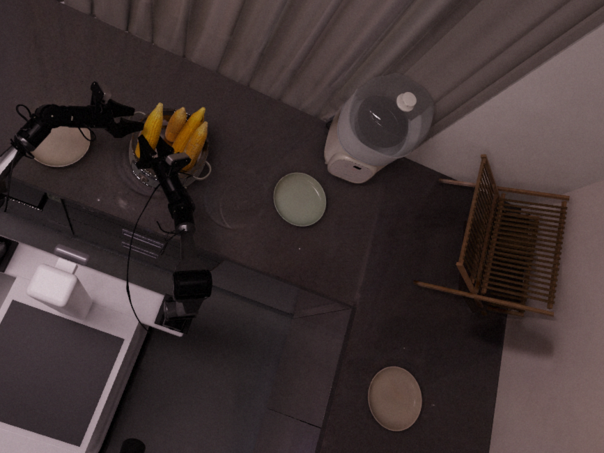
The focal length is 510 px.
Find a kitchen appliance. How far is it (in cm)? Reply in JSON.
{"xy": [368, 114], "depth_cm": 157.9}
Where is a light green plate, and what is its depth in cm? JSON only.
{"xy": [301, 190], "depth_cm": 183.7}
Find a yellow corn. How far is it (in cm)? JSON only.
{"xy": [155, 120], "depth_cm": 142.1}
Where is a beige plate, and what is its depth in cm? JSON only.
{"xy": [393, 401], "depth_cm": 170.0}
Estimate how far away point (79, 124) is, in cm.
130.2
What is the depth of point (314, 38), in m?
1.562
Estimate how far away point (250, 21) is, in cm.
157.9
